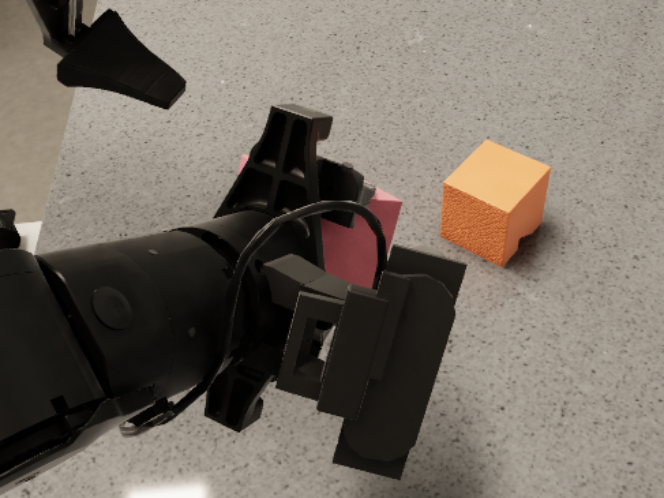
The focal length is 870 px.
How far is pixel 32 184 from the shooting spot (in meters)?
2.13

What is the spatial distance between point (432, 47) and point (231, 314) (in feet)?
2.18

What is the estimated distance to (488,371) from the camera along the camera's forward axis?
2.015 feet

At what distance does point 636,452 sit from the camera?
0.56 meters

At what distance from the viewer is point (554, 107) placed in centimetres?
81.6

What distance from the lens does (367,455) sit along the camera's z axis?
326mm

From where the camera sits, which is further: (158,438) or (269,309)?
(158,438)

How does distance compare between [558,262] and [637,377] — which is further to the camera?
[558,262]

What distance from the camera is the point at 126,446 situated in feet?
1.93

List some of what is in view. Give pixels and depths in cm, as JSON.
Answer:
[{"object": "orange block", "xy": [479, 198], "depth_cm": 64.9}]

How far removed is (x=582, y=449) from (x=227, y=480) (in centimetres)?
23.4

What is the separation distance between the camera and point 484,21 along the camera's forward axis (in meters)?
0.92

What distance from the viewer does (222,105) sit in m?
0.84

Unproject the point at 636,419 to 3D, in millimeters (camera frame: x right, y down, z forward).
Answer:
(205, 115, 581)

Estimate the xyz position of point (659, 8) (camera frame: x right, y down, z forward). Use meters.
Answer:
(0.344, -0.252, 0.920)

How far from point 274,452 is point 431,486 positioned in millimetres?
106

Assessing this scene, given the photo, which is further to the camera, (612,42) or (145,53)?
(612,42)

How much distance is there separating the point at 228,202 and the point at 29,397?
16.9 cm
